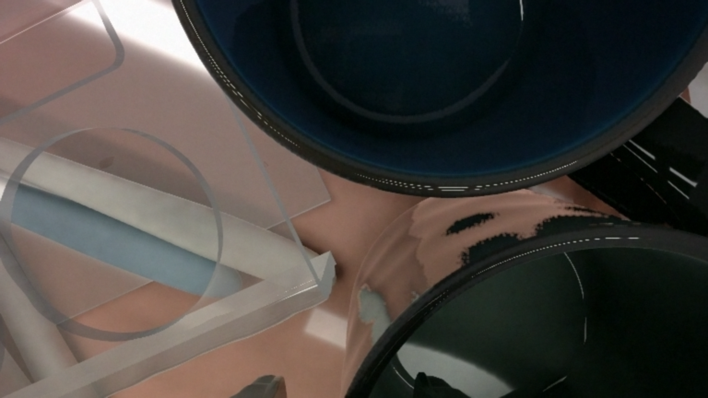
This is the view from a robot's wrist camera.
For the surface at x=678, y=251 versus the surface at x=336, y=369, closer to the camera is the surface at x=678, y=251.
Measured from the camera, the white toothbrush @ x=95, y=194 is 148mm away.
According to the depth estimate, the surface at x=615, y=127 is 79mm from the camera.
